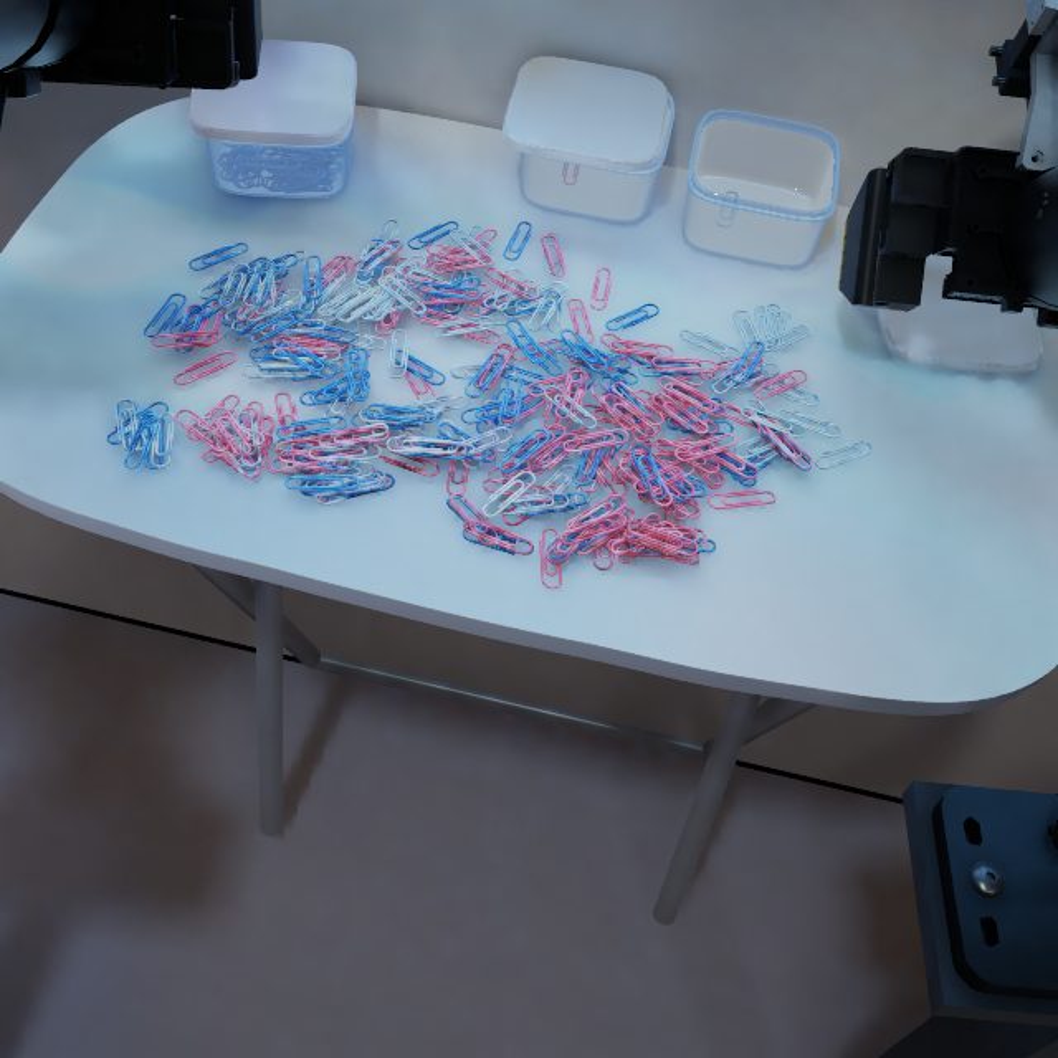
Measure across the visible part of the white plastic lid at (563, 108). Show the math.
Physical size ≈ 8.0 cm
Edges: (509, 99), (662, 127)
Apparent size = √((662 - 509)² + (127 - 99)²) = 156 px
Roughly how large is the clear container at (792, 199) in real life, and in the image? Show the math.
Physical size ≈ 7.5 cm
Edges: (687, 175), (836, 204)
Apparent size = √((836 - 687)² + (204 - 175)²) = 152 px
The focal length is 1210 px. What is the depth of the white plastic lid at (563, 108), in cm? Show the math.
Distance = focal length × physical size / apparent size = 1210 × 8.0 / 156 = 62.1 cm
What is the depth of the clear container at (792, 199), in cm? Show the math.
Distance = focal length × physical size / apparent size = 1210 × 7.5 / 152 = 59.7 cm
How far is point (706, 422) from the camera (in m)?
0.554
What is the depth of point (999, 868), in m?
0.416
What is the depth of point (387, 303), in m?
0.575
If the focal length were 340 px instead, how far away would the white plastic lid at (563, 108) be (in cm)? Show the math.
Distance = focal length × physical size / apparent size = 340 × 8.0 / 156 = 17.4 cm
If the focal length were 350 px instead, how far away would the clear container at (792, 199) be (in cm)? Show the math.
Distance = focal length × physical size / apparent size = 350 × 7.5 / 152 = 17.3 cm
